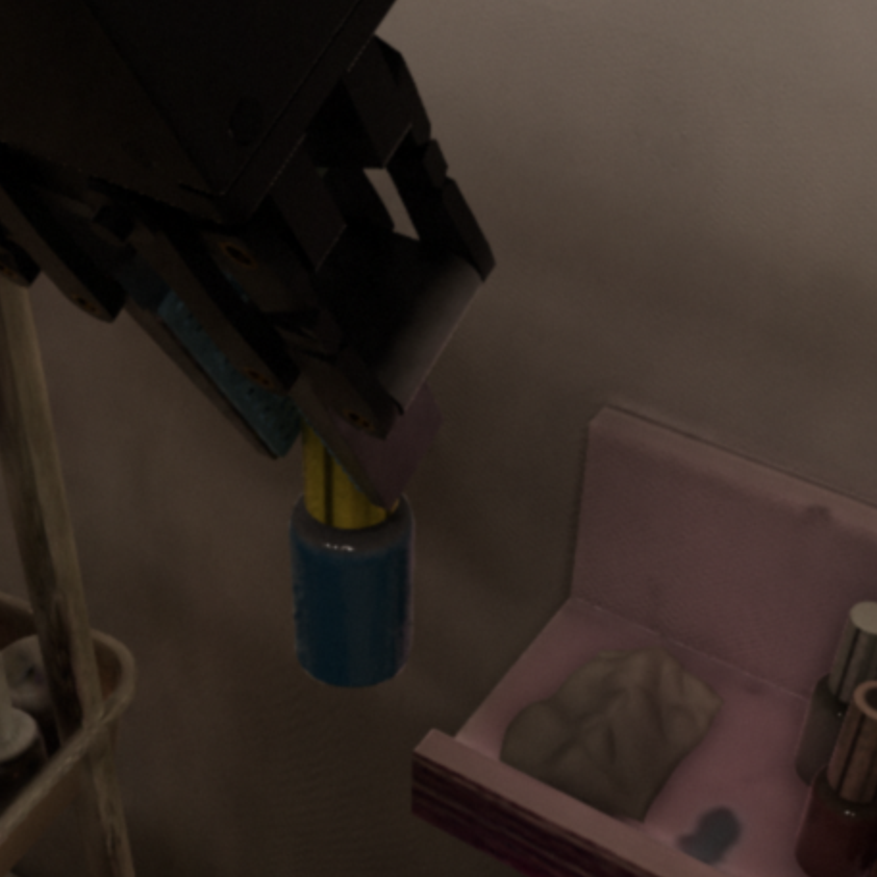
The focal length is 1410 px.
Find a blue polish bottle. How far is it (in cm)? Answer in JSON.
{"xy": [360, 637], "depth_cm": 32.1}
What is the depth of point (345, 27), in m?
0.170
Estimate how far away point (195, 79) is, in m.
0.151
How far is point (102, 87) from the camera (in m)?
0.150
